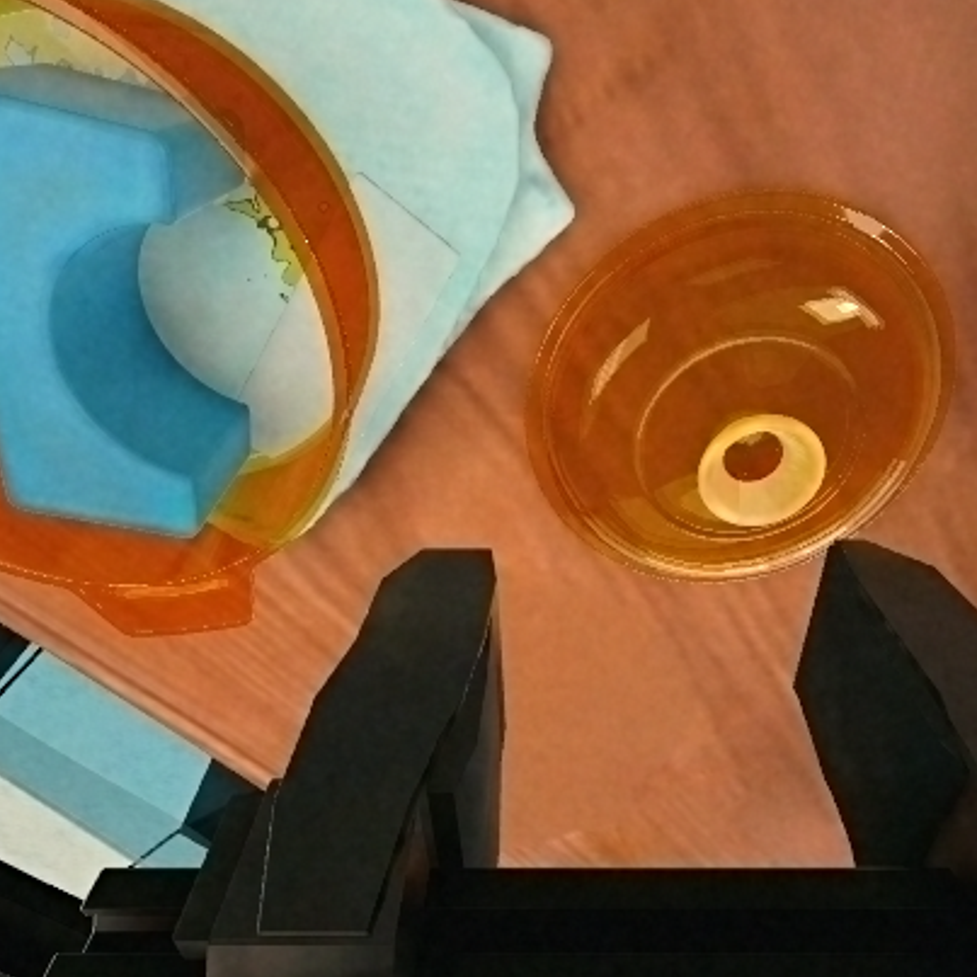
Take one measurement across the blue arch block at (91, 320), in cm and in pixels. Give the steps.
Physical size ≈ 6.7 cm
Edge pixels: (85, 72), (97, 523)
Size in pixels = sqrt((97 - 85)^2 + (523 - 72)^2) = 451 px
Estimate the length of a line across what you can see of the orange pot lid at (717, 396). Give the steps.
Physical size ≈ 8.6 cm
Edge pixels: (540, 485), (940, 285)
Size in pixels = sqrt((940 - 540)^2 + (485 - 285)^2) = 447 px
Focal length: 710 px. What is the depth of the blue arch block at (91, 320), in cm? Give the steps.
Distance from the camera = focal length * physical size / size in pixels = 710 * 6.7 / 451 = 10.5 cm
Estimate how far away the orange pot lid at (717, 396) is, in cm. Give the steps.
Distance from the camera = focal length * physical size / size in pixels = 710 * 8.6 / 447 = 13.7 cm
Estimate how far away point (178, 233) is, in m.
0.12
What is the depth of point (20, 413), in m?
0.11
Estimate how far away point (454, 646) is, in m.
0.07
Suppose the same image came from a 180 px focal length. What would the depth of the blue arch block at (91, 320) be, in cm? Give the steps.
Distance from the camera = focal length * physical size / size in pixels = 180 * 6.7 / 451 = 2.7 cm
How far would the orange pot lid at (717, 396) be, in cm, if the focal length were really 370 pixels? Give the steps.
Distance from the camera = focal length * physical size / size in pixels = 370 * 8.6 / 447 = 7.1 cm
